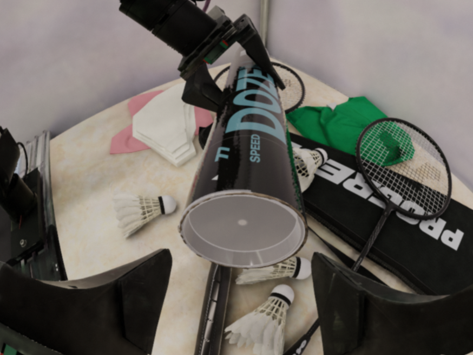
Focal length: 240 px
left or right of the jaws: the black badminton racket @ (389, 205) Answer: Right
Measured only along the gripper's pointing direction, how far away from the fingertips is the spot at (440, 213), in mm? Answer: 129 millimeters
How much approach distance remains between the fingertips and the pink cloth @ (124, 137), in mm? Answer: 322 millimeters
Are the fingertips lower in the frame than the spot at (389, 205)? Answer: Yes
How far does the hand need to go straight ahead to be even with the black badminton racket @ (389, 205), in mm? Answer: 137 millimeters
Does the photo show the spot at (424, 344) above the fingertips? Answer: No
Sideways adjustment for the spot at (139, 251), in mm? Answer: 149 millimeters left
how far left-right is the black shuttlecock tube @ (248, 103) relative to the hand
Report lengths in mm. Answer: 3 millimeters right
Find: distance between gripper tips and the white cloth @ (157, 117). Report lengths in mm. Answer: 414 millimeters
